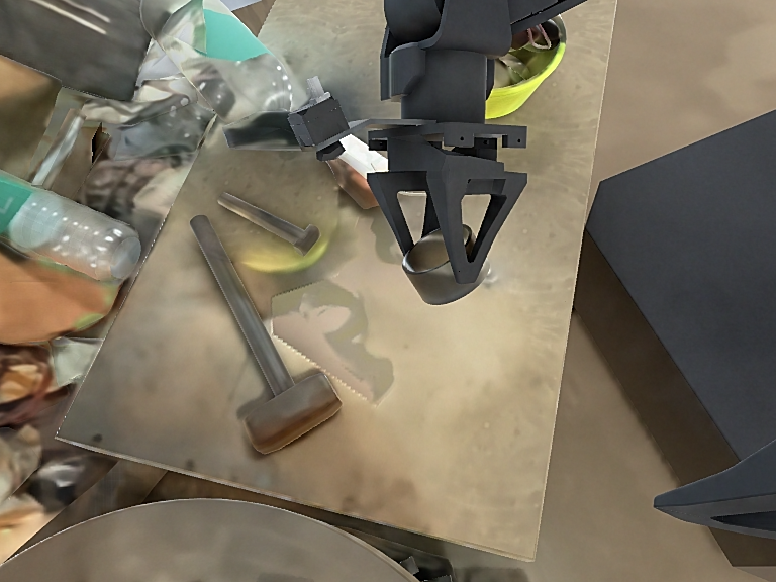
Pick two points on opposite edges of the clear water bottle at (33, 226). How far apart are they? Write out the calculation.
True size ≈ 7.7 cm
Edge pixels: (25, 247), (49, 191)
Apparent size = sqrt((49 - 25)^2 + (247 - 191)^2) = 61 px
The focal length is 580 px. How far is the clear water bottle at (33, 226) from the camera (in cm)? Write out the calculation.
Depth = focal length * true size / apparent size = 580 * 7.7 / 61 = 73.2 cm
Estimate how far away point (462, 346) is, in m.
0.61
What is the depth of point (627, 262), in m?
0.81
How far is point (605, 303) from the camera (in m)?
0.88
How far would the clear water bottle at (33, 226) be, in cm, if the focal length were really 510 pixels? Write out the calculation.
Depth = focal length * true size / apparent size = 510 * 7.7 / 61 = 64.4 cm
